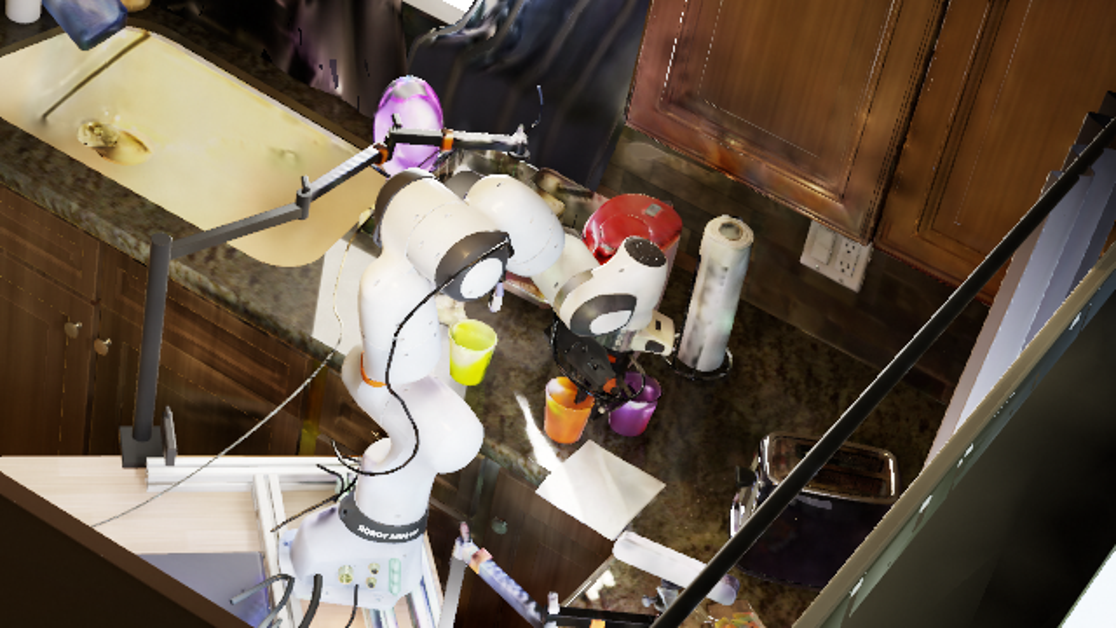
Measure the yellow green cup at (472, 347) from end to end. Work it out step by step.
Real size: about 10.8 cm
Opposite edges: (472, 319), (472, 385)
Size in the image = 385 - 319 = 66 px
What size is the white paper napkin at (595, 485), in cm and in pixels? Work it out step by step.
Real size: about 15.3 cm
Opposite edges: (559, 464), (639, 512)
Size in the image = sqrt((639 - 559)^2 + (512 - 464)^2) = 93 px
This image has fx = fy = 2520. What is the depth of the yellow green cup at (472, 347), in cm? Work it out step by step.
Depth = focal length * real size / size in the image = 2520 * 10.8 / 66 = 412.4 cm
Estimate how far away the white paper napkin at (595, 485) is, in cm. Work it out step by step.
Depth = focal length * real size / size in the image = 2520 * 15.3 / 93 = 414.6 cm
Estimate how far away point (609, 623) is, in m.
3.381
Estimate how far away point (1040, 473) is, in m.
2.303
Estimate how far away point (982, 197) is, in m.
3.612
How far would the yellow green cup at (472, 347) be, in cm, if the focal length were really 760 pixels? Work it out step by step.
Depth = focal length * real size / size in the image = 760 * 10.8 / 66 = 124.4 cm
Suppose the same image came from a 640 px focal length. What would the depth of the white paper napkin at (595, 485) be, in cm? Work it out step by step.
Depth = focal length * real size / size in the image = 640 * 15.3 / 93 = 105.3 cm
